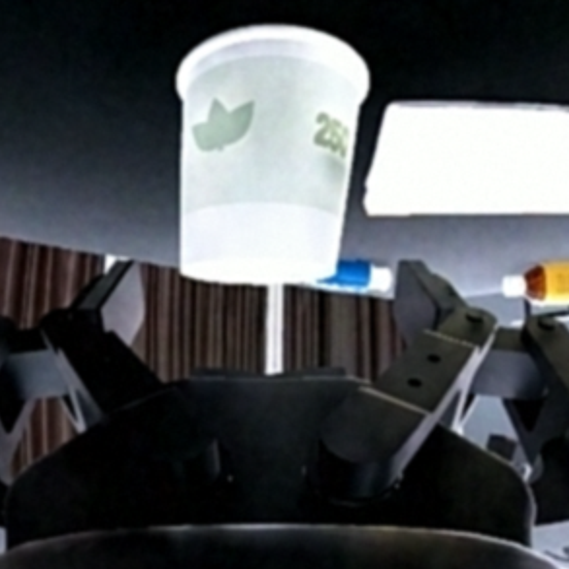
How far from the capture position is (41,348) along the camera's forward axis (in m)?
0.10

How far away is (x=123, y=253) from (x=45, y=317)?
1.342 feet

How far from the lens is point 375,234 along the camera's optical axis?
0.40m

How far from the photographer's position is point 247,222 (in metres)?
0.13

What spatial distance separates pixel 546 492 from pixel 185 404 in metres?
0.06

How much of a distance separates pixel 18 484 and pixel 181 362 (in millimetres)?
947

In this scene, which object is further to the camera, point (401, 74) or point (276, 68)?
point (401, 74)

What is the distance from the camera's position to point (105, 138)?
20.4 centimetres

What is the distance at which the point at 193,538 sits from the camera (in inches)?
1.07

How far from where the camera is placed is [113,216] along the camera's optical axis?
0.34 metres

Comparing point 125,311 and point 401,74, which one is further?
point 401,74

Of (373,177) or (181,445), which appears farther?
(373,177)

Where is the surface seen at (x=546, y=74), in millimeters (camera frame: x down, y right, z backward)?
(-80, 105, -143)

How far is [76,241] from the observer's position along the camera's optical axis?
43.0 centimetres

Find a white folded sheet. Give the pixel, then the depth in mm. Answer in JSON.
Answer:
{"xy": [465, 156], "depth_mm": 215}

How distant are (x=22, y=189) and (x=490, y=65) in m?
0.29

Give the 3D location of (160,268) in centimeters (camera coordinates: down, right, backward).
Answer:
(-3.1, -26.7, -94.5)

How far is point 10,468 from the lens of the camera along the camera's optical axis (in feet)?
2.22
